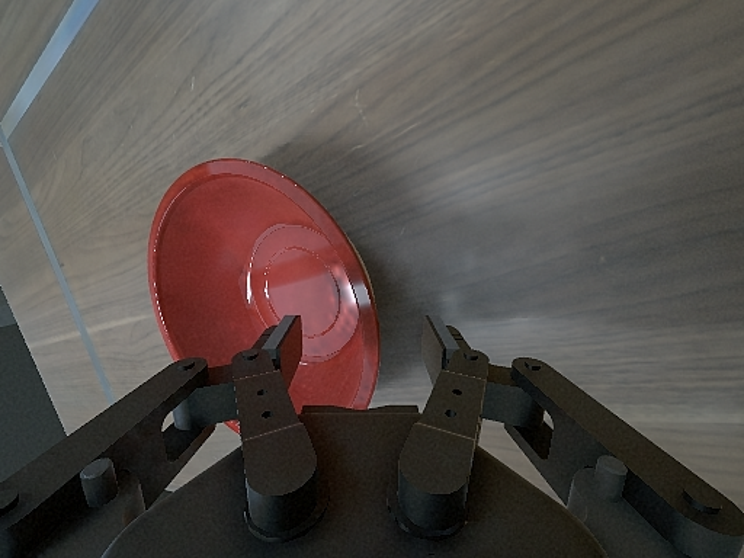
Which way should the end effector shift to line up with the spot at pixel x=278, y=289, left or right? Left
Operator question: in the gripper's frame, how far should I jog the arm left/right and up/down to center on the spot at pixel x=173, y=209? Left: 106 mm and up: 56 mm
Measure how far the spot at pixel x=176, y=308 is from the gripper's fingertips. 141 mm
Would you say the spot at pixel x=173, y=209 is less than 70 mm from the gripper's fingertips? No
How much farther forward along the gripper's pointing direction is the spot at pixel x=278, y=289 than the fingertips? 77 mm
